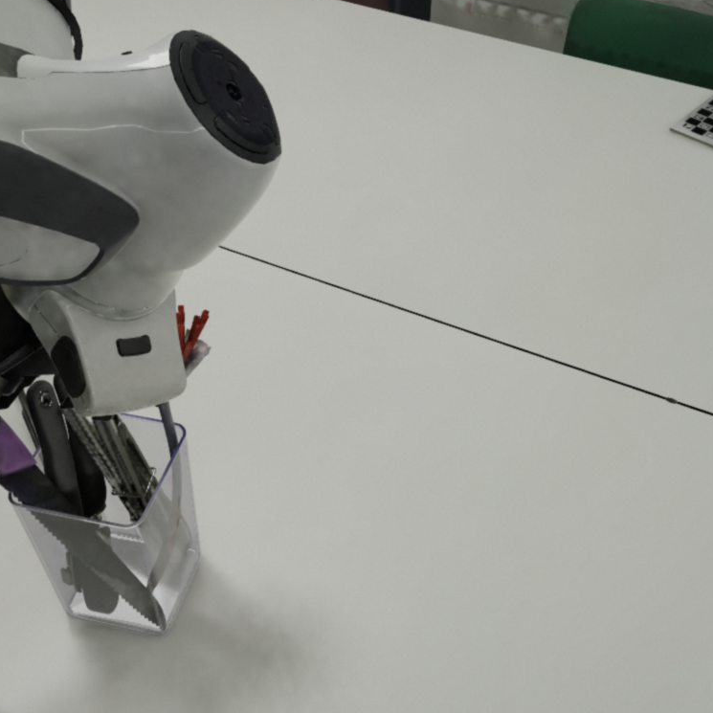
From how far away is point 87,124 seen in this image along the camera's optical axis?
1.289 ft

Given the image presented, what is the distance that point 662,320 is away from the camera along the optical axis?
1084mm

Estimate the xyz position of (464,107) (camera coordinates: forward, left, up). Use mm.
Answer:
(1454, -171, 391)

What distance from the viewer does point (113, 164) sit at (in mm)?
403

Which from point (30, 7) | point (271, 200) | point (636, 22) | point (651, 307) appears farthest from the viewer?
point (636, 22)

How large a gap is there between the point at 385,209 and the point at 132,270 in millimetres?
805

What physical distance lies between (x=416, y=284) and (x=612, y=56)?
34.81 inches

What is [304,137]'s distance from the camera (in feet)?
4.526

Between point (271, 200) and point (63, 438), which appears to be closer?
point (63, 438)

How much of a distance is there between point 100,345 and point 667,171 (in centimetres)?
104.9

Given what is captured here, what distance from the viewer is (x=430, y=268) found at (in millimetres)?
1152

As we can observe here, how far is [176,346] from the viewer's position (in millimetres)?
532

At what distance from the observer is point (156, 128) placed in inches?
15.83

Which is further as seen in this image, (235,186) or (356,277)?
(356,277)

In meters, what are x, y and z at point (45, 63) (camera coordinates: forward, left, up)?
(0.396, 0.130, 0.123)

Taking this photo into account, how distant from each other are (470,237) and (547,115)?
360mm

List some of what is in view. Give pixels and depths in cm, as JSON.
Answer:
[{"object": "clear utensil holder", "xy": [147, 592], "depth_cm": 72.6}]

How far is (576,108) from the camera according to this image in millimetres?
1458
